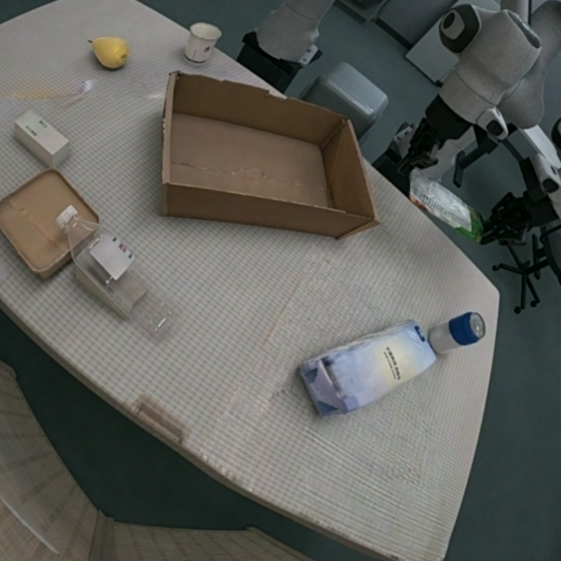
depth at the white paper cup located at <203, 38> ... 63.2 centimeters
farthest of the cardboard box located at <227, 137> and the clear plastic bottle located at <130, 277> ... the cardboard box
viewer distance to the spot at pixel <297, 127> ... 71.0 centimeters
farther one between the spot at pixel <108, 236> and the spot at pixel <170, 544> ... the spot at pixel <170, 544>
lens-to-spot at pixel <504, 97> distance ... 62.7 centimeters
